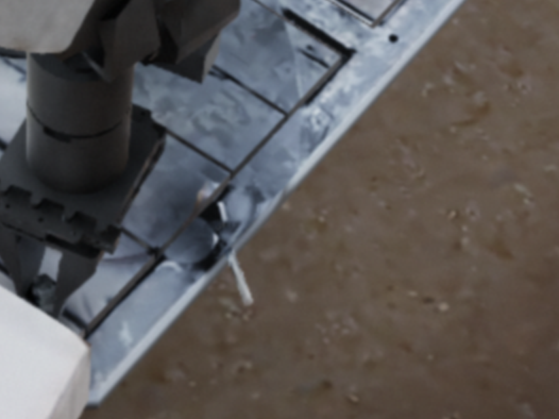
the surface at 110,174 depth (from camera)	37.3 inches.
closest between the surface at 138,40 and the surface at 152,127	The surface at 138,40.
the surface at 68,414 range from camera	38.0 inches.
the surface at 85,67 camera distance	34.1 inches.
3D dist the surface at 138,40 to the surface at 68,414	9.4 inches.
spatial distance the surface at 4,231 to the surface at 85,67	5.5 inches.
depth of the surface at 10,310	37.0 inches.
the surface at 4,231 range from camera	37.8 inches.
